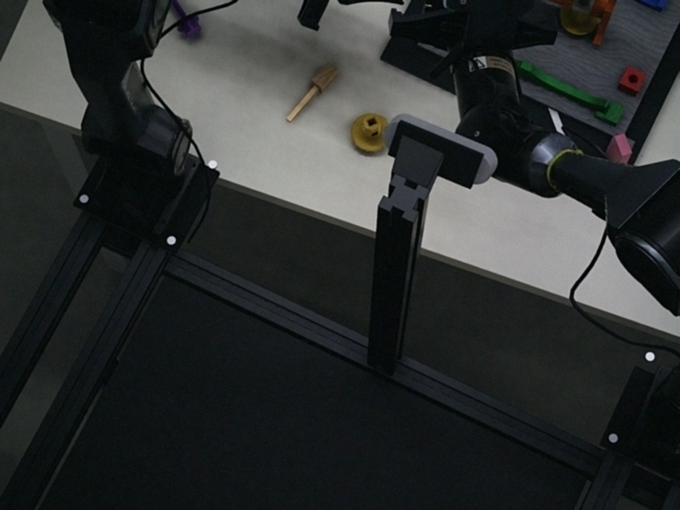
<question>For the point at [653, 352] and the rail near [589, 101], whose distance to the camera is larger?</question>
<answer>The point at [653, 352]</answer>
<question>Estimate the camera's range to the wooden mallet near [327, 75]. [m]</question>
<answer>Approx. 1.84 m</answer>
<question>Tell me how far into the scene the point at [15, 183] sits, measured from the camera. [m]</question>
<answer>Approx. 2.62 m</answer>
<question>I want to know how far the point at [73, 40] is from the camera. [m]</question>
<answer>Approx. 1.40 m</answer>
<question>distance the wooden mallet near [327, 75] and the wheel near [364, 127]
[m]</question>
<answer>Approx. 0.08 m</answer>
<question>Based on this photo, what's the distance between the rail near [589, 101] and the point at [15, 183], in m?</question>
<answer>Approx. 1.11 m</answer>
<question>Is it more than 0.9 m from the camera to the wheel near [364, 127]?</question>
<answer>Yes</answer>
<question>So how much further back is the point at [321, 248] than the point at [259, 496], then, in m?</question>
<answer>Approx. 0.86 m</answer>
